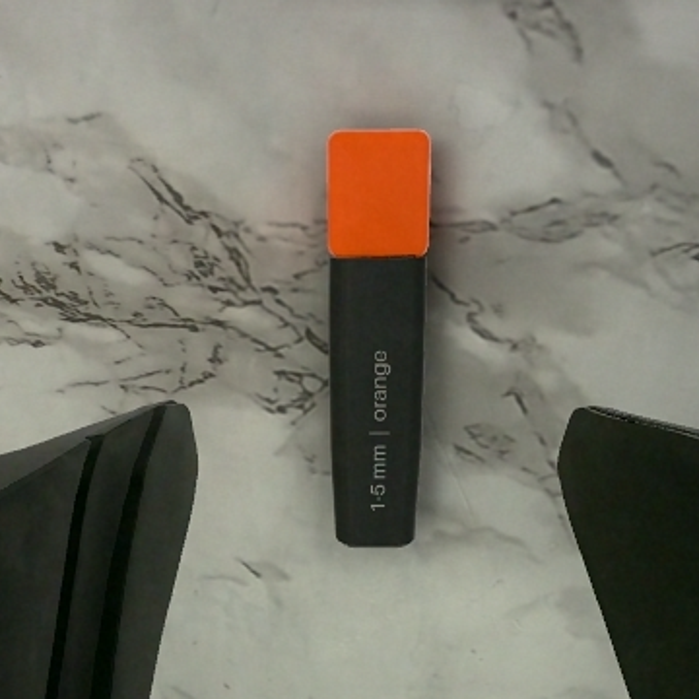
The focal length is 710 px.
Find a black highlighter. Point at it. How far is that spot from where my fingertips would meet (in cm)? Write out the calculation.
Where the fingertips would meet: at (387, 386), depth ≈ 10.0 cm
Black highlighter: at (391, 391), depth ≈ 17.4 cm
Ahead = object depth - fingertip depth = 17.4 - 10.0 = 7.4 cm
Right of the fingertips ≈ 0.7 cm
Down from the fingertips ≈ 0.5 cm
Distance = √(ahead² + right² + down²) = √(7.4² + 0.7² + 0.5²) = 7.4 cm
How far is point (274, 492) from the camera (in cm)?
19.6
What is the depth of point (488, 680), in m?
0.208
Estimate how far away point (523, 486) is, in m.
0.195
